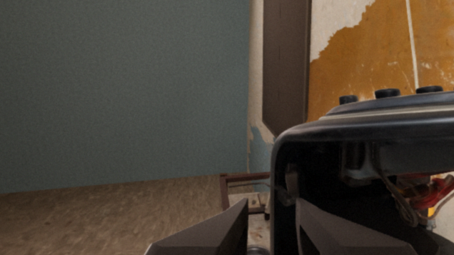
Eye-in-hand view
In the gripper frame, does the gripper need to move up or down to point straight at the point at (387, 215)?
Go down.
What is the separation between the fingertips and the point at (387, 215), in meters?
The fingertips are 0.086m from the point at (387, 215).
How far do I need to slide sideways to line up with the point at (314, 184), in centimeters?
That's 3.0cm right.
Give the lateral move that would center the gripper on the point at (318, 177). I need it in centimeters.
3.3cm right, approximately.
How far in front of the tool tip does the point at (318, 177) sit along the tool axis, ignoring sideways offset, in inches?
That'd be 1.8in.
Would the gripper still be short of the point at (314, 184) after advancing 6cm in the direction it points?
No.
